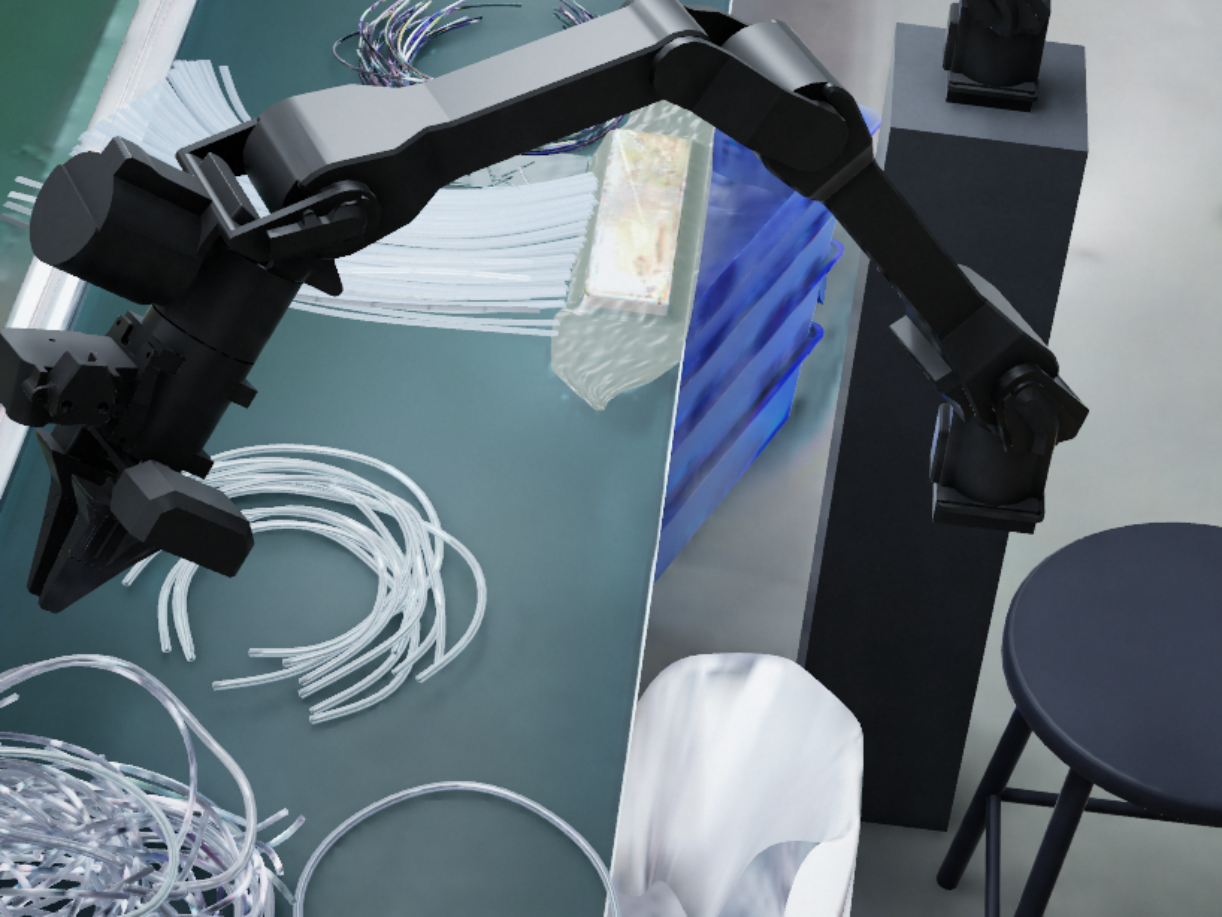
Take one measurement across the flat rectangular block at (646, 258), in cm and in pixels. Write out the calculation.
True span ≈ 7.7 cm
Edge pixels: (582, 244), (698, 270)
Span in pixels = √((698 − 582)² + (270 − 244)²) = 119 px
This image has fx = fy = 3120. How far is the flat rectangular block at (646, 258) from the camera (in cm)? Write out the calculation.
Distance = focal length × true span / span in pixels = 3120 × 7.7 / 119 = 201.9 cm
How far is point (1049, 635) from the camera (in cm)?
221.9
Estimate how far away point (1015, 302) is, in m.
2.271
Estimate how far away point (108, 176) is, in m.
1.428
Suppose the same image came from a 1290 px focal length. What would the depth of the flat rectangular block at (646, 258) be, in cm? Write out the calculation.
Distance = focal length × true span / span in pixels = 1290 × 7.7 / 119 = 83.5 cm
